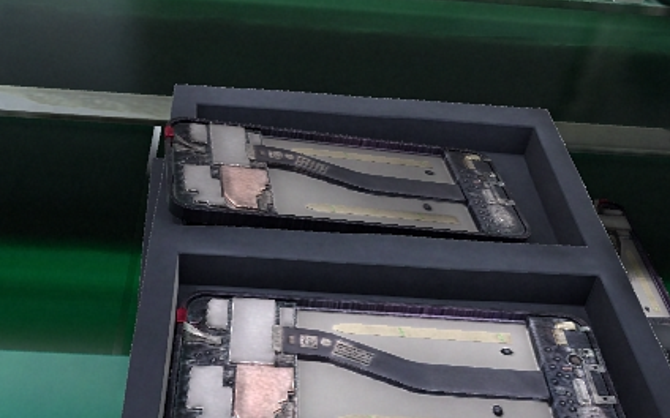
- Quick one: depth of point (316,355)? (in inches) Tell me briefly.
- Close to 12.9 inches.
- Work out whether point (451,111) or point (658,412) is the more distant one. Tell me briefly.
- Point (451,111) is further.
- Depth comparison between point (498,223) and point (533,409): which is farther? Tell me briefly.
- Point (498,223) lies farther out.
- Please report the distance between the lens and point (531,81). (in inches) Tell me briefly.
- About 37.3 inches.
- Distance of point (587,417) relative to point (533,409)? (in inches) Tell me briefly.
- It's about 0.8 inches.
- How far from point (316,355) is point (498,223)? (in inches) Tell me briefly.
- Straight line: 4.7 inches.
- Estimate the camera's range to point (587,417). (in inches) Tell me briefly.
- Looks like 12.4 inches.
- Point (531,81) to point (658,412), how far? (in inches) Tell me briefly.
- roughly 26.8 inches
